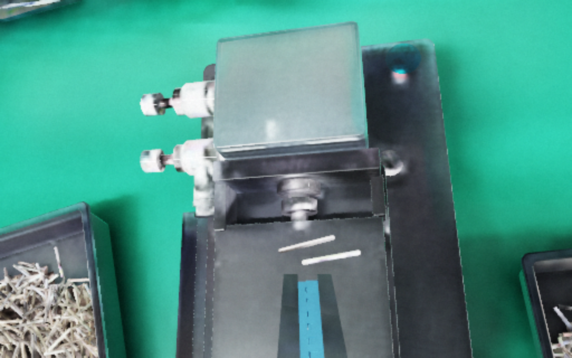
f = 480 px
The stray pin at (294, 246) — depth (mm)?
Roughly 207 mm.

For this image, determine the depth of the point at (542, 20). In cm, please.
Its depth is about 35.2 cm.

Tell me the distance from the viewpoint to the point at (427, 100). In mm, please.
Approximately 294 mm.

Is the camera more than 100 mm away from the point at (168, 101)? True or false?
True

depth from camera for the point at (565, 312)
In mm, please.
The depth is 292 mm.

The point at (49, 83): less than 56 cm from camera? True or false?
True

